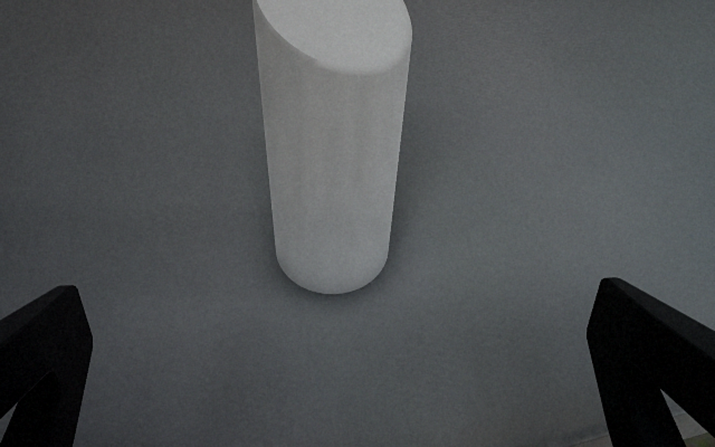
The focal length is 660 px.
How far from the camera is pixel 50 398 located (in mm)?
104

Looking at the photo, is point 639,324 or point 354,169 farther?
point 354,169

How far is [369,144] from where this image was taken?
150 millimetres

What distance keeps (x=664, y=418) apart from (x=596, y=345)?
1.7cm

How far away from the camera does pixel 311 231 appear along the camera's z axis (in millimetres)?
171

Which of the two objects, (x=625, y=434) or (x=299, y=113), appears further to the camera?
(x=299, y=113)

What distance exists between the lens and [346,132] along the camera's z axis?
145 millimetres

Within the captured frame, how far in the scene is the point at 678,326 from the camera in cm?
9.2

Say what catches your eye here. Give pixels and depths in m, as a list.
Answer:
- small white cylinder (358, 50): 0.135 m

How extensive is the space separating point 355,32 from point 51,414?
90mm

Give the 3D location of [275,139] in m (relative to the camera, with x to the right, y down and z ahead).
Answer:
(-0.019, -0.020, 0.154)

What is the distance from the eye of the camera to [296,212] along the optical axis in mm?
168

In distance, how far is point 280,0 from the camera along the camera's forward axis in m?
0.13

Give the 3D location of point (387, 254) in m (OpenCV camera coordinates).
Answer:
(0.009, 0.009, 0.197)

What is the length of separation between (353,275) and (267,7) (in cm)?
8.1

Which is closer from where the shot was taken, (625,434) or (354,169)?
(625,434)

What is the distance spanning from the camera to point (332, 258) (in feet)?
0.58
